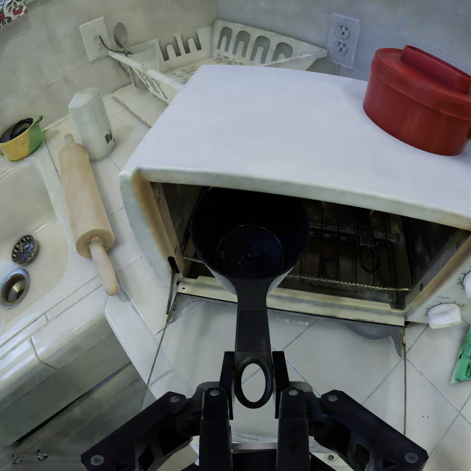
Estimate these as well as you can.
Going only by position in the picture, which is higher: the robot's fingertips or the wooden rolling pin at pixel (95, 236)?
The wooden rolling pin at pixel (95, 236) is higher in the picture.
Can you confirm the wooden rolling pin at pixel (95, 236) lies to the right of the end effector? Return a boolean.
False
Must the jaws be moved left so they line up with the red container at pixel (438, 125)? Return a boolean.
False
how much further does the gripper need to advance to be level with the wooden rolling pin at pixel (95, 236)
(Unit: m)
About 0.217 m along the axis.
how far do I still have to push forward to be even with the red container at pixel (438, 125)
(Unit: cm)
6.5 cm along the approach axis.
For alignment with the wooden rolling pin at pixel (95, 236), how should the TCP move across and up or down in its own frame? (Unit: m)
Move the gripper 0.217 m left and 0.052 m up.
